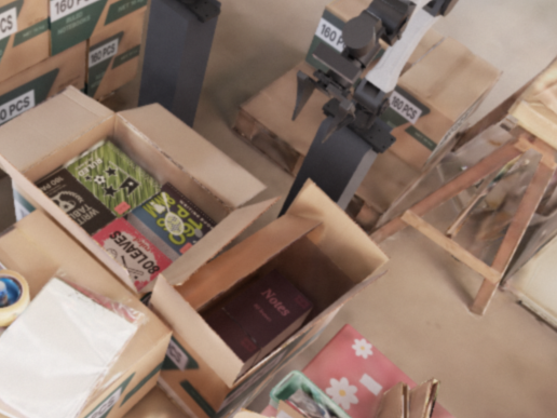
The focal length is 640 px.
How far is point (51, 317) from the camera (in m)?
1.30
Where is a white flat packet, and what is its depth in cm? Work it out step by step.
Location: (76, 358)
Edges: (7, 416), (93, 291)
Span in the image = √((93 - 7)² + (416 - 291)²) = 152 px
Physical span ≈ 30.5 cm
Distance = focal length · physical span / span in the image = 640 · 30.5 / 152 = 128.4 cm
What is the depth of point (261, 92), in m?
2.70
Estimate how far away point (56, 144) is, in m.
1.59
